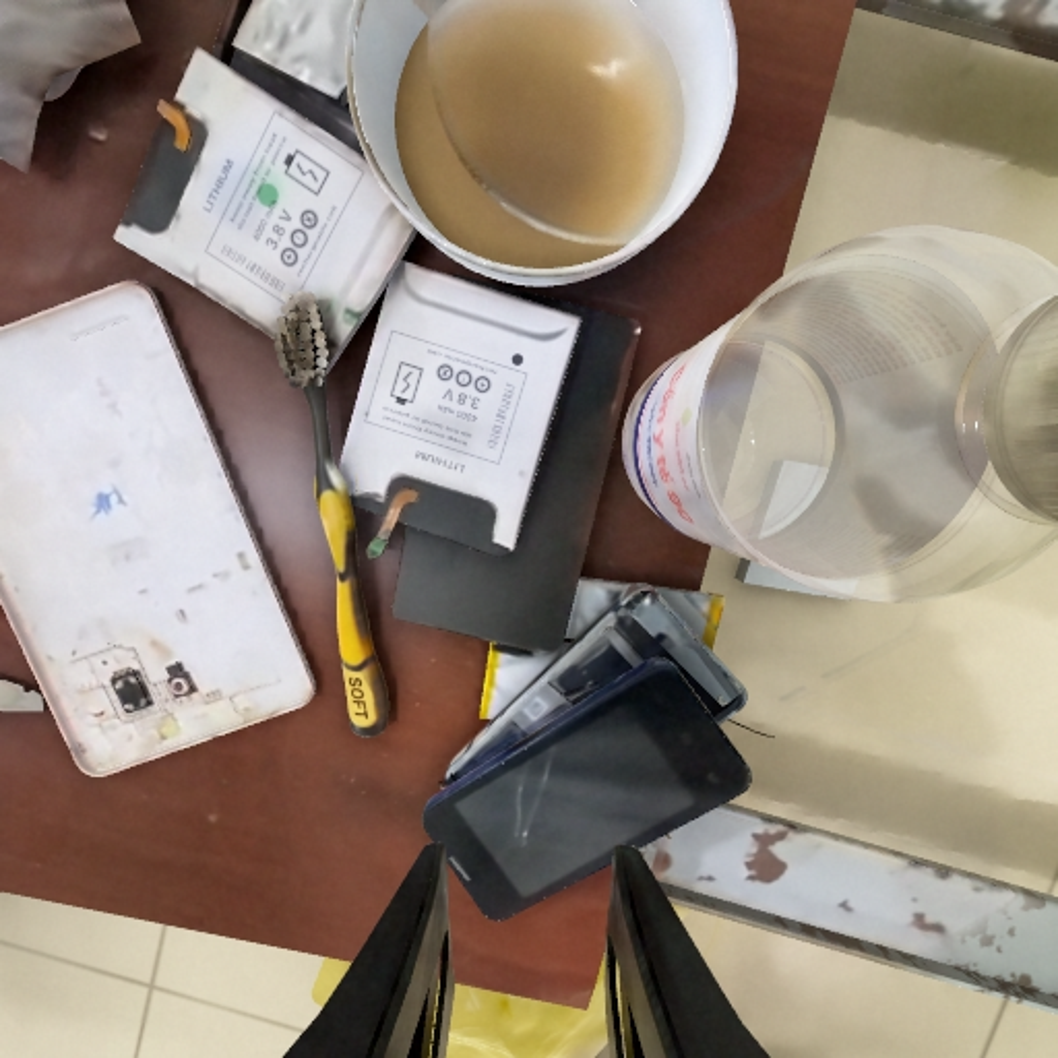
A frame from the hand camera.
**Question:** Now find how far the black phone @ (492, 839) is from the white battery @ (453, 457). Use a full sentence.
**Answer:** Measured in 3D, the distance from the white battery @ (453, 457) to the black phone @ (492, 839) is 14.8 centimetres.

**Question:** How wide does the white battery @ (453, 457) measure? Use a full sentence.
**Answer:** The true width of the white battery @ (453, 457) is 7.4 centimetres.

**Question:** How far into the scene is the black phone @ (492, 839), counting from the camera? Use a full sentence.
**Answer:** The depth of the black phone @ (492, 839) is 20.8 centimetres.

